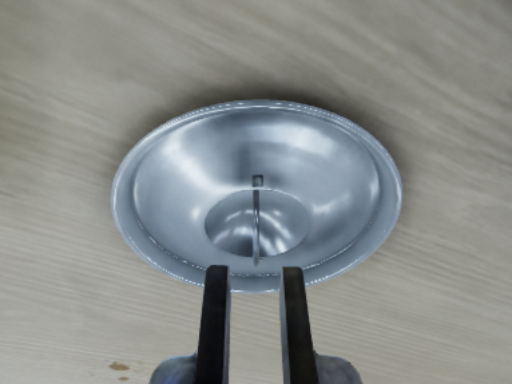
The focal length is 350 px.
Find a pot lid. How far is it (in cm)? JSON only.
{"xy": [341, 185], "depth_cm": 13.8}
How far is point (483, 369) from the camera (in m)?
0.28
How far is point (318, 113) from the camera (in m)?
0.11
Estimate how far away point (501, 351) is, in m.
0.26
